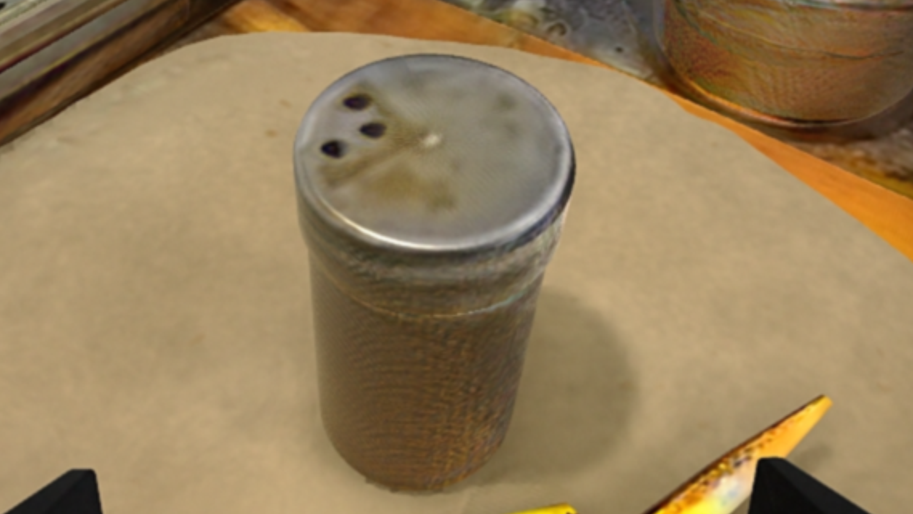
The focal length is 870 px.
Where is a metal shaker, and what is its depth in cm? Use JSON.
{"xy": [398, 286], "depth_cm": 18.0}
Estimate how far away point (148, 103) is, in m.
0.373
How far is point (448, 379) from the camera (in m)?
0.209
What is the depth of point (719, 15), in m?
0.364
